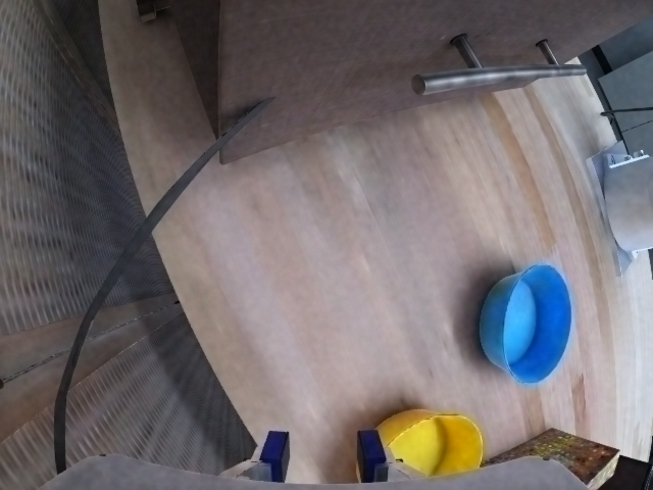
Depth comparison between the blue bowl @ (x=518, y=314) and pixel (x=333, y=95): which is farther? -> blue bowl @ (x=518, y=314)
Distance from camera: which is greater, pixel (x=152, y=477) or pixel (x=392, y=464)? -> pixel (x=392, y=464)
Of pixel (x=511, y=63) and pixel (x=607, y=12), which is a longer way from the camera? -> pixel (x=511, y=63)
